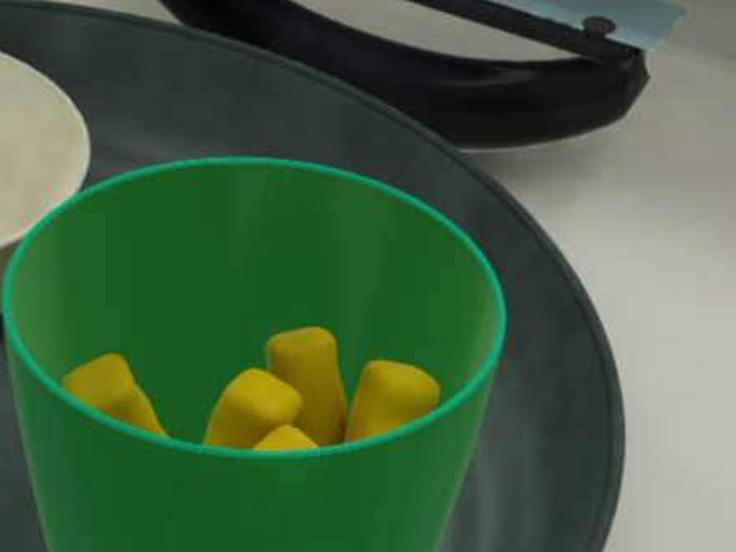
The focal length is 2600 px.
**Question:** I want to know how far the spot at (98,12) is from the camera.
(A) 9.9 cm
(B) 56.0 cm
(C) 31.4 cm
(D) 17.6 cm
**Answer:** B

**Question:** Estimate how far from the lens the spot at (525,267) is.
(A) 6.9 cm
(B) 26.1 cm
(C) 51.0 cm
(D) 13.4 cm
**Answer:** C

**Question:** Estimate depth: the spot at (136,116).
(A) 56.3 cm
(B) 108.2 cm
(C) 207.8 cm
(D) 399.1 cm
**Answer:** A

